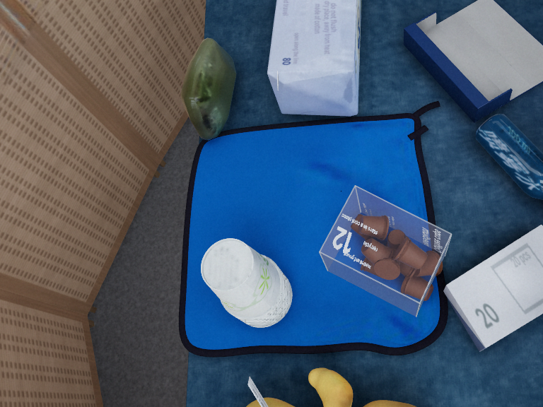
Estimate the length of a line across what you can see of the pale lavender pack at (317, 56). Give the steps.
Actual size: about 11.4 cm
Endpoints: (269, 55), (359, 58)
Size in the image = sqrt((359 - 269)^2 + (58 - 55)^2) = 90 px
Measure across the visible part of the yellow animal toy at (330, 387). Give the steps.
Actual size: about 3.8 cm
Endpoints: (313, 387), (351, 387)
Size in the image = 351 - 313 = 38 px
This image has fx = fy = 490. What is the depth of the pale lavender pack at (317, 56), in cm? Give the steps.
Distance = focal length * actual size / size in the image = 490 * 11.4 / 90 = 62.1 cm
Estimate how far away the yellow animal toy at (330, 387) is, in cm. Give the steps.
Distance = focal length * actual size / size in the image = 490 * 3.8 / 38 = 49.0 cm
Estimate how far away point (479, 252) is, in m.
0.571
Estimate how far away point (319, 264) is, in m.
0.601
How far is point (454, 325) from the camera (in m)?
0.547
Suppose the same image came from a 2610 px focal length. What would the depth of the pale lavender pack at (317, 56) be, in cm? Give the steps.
Distance = focal length * actual size / size in the image = 2610 * 11.4 / 90 = 330.6 cm
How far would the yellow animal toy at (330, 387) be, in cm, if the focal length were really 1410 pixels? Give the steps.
Distance = focal length * actual size / size in the image = 1410 * 3.8 / 38 = 141.0 cm
